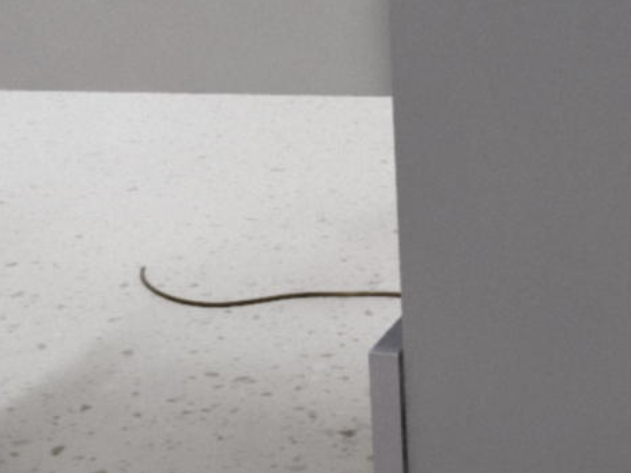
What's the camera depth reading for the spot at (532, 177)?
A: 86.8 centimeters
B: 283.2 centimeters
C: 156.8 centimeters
A
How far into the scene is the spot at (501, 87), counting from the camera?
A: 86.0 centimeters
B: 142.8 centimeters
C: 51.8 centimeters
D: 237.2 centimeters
A
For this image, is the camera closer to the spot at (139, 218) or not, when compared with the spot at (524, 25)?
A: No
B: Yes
A
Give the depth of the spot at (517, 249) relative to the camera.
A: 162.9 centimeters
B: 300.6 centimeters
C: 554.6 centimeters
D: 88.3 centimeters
D
